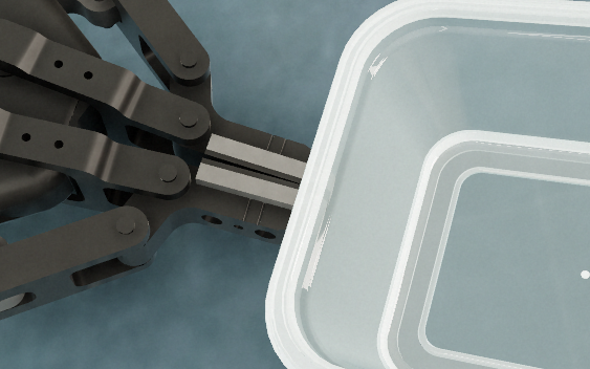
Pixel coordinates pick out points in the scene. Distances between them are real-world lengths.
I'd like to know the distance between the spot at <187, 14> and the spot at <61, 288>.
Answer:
14.0cm
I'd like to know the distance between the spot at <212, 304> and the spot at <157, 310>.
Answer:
1.9cm
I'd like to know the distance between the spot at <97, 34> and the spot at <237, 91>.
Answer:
7.1cm
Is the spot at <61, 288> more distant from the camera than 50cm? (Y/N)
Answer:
N
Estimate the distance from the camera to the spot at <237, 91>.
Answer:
34.0cm
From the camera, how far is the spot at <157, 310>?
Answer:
31.0cm
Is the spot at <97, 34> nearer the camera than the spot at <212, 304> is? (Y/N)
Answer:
N
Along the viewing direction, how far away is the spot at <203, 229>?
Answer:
31.9cm
